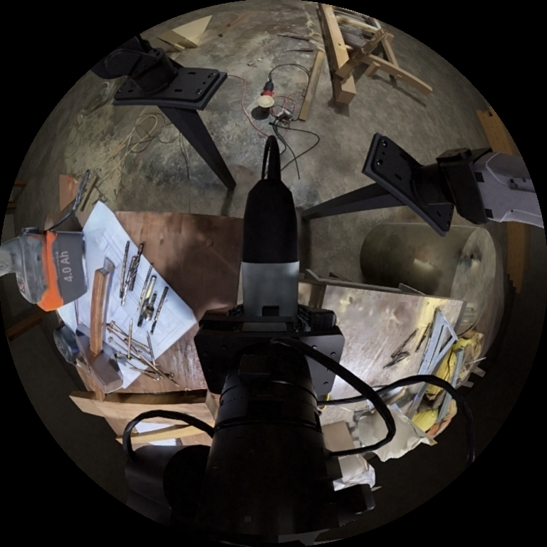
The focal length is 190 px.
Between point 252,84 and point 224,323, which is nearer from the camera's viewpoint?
point 224,323

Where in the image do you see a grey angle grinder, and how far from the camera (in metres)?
(270,219), 0.160 metres

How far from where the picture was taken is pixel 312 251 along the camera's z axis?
1118mm

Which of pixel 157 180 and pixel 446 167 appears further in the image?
pixel 157 180

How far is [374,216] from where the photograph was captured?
1083mm

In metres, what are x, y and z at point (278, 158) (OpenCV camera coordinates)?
(0.004, -0.109, 0.157)

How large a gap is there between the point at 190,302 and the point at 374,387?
0.415 meters

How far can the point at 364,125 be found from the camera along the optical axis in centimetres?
92.7

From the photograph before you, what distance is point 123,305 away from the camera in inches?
9.15

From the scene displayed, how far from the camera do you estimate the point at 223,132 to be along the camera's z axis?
3.008 ft

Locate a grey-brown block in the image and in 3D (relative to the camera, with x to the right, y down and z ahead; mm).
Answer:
(107, 371), at (-287, 169, 205)

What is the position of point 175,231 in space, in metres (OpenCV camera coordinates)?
(-0.129, -0.056, 0.223)

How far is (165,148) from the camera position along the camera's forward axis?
90.9cm

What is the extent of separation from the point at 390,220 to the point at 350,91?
35.32 inches

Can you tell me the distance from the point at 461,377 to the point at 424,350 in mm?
884

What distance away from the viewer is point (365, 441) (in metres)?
0.273

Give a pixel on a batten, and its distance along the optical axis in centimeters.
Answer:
(308, 99), 85.5 centimeters

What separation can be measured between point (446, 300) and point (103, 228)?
2.228 feet

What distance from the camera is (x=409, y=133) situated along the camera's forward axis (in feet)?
3.052

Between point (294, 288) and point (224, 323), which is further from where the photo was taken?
point (294, 288)
